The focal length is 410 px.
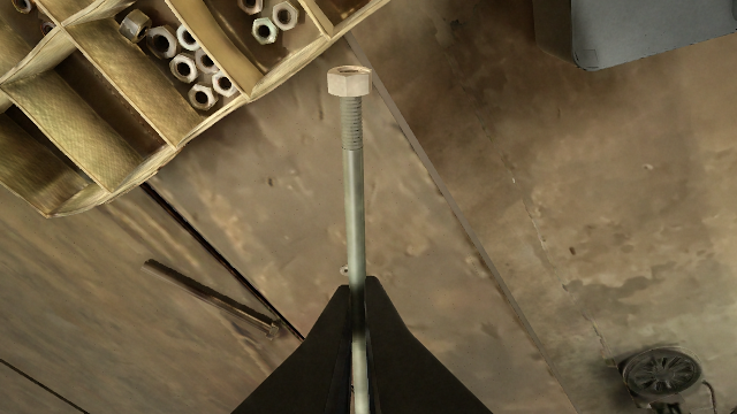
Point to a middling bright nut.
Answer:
(273, 36)

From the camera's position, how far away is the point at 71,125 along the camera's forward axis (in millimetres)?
201

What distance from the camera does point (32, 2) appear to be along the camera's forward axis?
0.623 feet

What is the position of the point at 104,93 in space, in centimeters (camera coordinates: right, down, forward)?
(-13.9, -5.9, 21.3)

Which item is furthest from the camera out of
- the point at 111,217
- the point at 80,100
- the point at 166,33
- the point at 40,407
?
the point at 40,407

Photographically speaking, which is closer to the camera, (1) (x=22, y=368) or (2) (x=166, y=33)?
(2) (x=166, y=33)

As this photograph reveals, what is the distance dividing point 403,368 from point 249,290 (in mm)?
242

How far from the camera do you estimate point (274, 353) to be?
0.32m

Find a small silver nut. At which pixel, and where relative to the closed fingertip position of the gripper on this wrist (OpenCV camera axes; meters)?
[195, 70], offset (-0.083, -0.093, 0.087)

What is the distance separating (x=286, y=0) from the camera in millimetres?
192

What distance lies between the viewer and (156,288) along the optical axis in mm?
284

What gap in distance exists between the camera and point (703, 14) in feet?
2.38

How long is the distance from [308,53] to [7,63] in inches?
5.48

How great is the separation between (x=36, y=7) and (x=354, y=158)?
0.20 meters

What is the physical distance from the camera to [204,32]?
176 millimetres

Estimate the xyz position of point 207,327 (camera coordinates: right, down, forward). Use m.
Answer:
(-0.120, 0.090, 0.304)

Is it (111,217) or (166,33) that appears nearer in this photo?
(166,33)

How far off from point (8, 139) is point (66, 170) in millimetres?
29

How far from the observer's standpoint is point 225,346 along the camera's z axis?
12.38 inches

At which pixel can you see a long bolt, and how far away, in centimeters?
[176, 283], 27.3 centimeters
